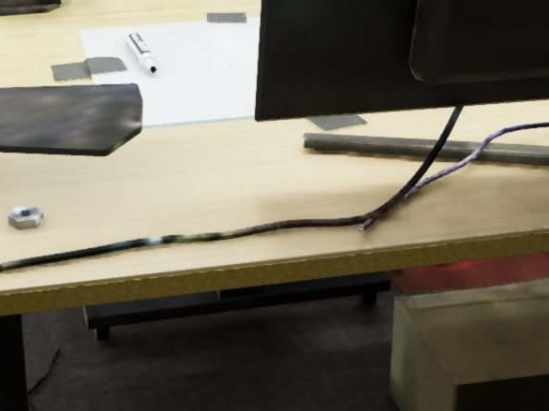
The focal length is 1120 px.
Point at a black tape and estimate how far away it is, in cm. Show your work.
Location: (94, 66)
Edges: (52, 74), (122, 61)
Apparent span = √((122 - 52)² + (74 - 61)²) = 71 px
True span ≈ 7.8 cm
Distance = focal length × true span / apparent span = 1120 × 7.8 / 71 = 123.0 cm
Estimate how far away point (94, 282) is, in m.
0.813
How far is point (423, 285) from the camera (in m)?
2.210
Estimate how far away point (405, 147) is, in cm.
99.9
